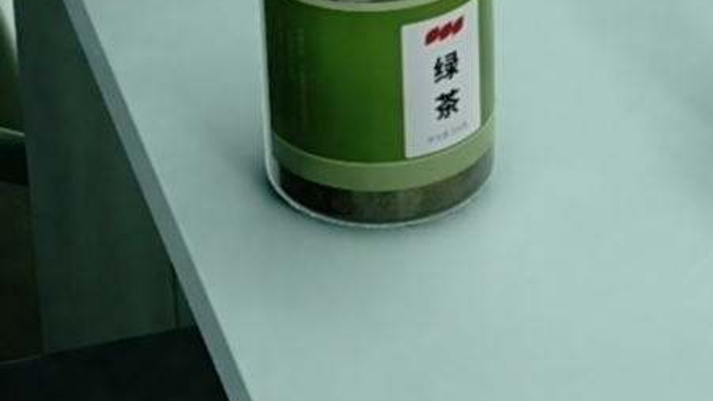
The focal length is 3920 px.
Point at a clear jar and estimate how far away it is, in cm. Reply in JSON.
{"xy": [386, 97], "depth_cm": 134.6}
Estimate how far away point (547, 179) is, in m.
1.403
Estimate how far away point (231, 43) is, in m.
1.489
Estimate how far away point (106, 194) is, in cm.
195.4
